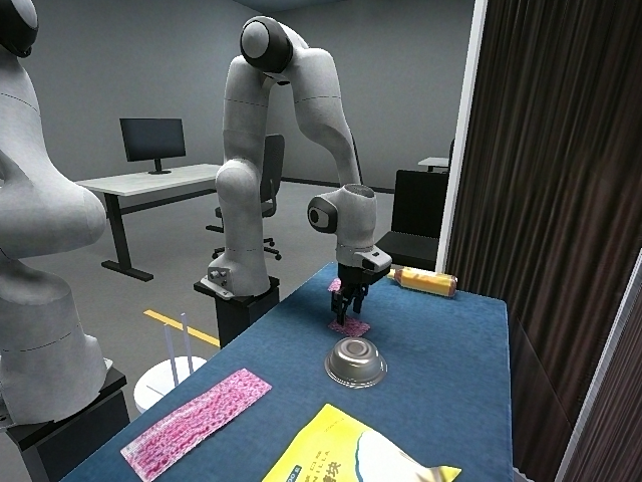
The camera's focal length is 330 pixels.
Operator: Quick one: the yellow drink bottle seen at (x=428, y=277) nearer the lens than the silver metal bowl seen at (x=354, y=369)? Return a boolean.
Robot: false
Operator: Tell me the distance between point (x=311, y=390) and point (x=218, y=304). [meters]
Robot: 0.474
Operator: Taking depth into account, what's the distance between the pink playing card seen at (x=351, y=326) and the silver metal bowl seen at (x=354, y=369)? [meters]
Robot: 0.187
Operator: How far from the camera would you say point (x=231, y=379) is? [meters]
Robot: 0.675
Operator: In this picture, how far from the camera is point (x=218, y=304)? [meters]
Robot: 1.010
